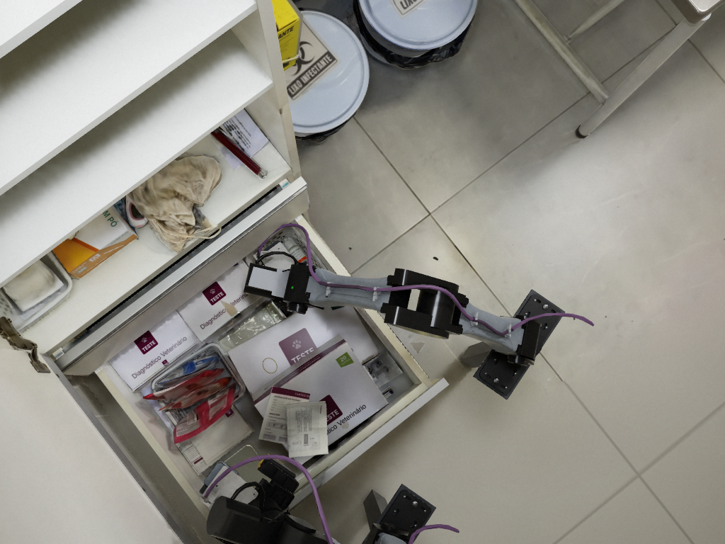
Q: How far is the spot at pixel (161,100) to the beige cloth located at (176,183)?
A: 0.39 meters
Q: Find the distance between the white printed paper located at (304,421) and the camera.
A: 1.81 meters
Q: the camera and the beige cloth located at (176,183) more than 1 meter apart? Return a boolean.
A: True
